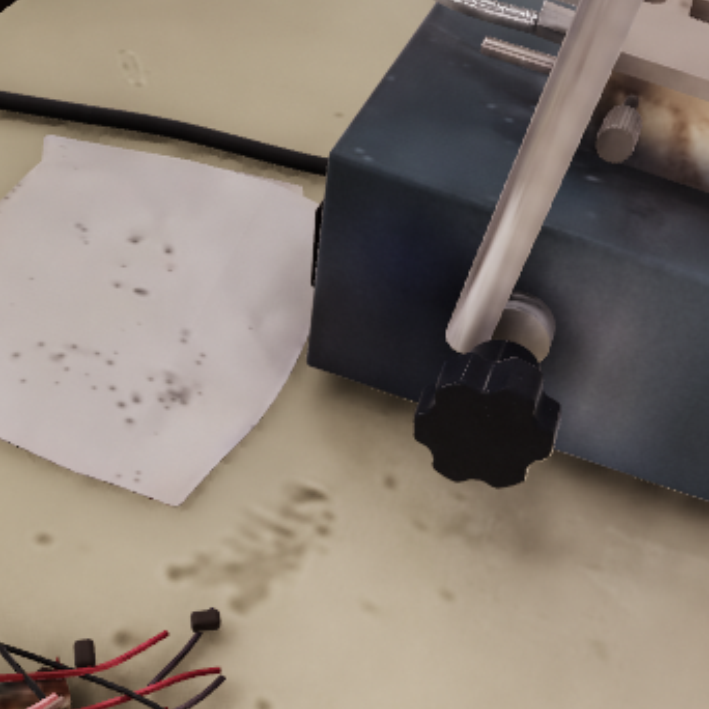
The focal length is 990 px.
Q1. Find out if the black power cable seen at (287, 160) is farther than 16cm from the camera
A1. Yes.

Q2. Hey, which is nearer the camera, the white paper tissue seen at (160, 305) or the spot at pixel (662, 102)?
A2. spot at pixel (662, 102)

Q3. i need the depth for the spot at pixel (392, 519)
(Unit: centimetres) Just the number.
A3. 23.4

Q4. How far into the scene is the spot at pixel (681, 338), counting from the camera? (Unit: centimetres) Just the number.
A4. 21.6

